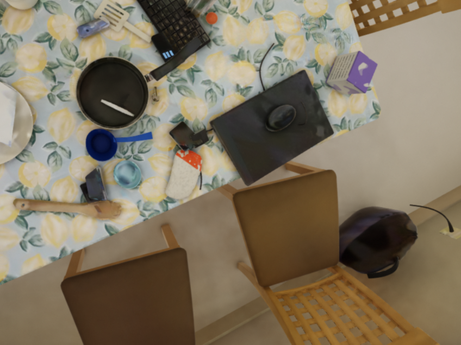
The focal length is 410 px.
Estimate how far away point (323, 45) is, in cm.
130.9
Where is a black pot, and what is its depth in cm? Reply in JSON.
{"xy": [114, 82], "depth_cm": 113.5}
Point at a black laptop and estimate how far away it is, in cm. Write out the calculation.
Pixel: (252, 135)
Edge pixels: (227, 154), (319, 101)
Apparent size = sqrt((319 - 227)^2 + (154 - 101)^2) = 106 px
Physical size ≈ 33.5 cm
Depth = focal length * physical size / apparent size = 410 * 33.5 / 106 = 129.6 cm
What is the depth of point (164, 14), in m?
1.15
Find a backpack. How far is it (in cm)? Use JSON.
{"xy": [363, 240], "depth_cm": 174.5}
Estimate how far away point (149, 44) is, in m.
1.16
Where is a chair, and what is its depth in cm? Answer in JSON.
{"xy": [296, 238], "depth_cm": 163.6}
